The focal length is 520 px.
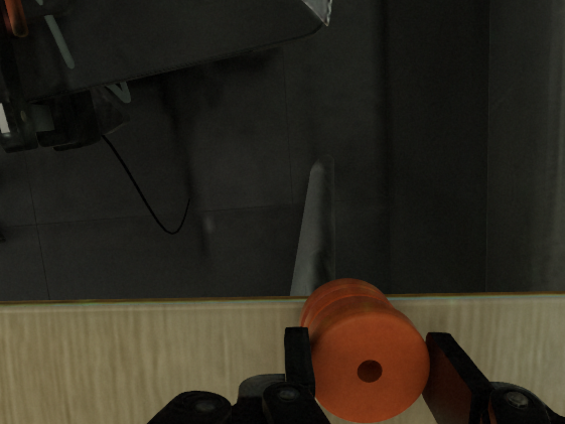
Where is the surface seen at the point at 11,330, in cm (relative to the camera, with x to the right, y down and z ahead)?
(-10.5, 4.6, 20.0)

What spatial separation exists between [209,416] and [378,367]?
2.75 inches

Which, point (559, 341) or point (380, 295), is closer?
point (380, 295)

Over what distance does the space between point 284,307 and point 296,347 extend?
5.7 cm

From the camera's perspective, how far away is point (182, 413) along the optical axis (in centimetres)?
10.7

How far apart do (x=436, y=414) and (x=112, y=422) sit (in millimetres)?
130

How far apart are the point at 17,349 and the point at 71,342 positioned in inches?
0.82

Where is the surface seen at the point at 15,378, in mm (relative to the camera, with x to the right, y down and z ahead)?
(-105, 65, 204)

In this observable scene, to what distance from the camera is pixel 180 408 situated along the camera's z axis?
109 mm

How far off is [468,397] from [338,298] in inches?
2.44

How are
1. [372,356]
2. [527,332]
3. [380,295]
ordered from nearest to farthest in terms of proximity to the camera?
[372,356], [380,295], [527,332]

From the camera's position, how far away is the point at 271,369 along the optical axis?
20.8cm

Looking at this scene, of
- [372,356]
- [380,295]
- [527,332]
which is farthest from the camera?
[527,332]

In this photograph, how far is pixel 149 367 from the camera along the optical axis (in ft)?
0.67

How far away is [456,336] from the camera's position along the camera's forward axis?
210mm

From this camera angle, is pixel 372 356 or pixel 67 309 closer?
pixel 372 356

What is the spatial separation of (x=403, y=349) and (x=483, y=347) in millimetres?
74

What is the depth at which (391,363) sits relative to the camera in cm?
15.6

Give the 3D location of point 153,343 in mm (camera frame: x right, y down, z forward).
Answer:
(-51, 52, 204)

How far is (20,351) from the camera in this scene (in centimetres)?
20.2

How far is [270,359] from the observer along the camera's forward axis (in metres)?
0.21

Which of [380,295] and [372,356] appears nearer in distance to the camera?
[372,356]

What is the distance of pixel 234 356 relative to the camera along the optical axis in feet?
0.68
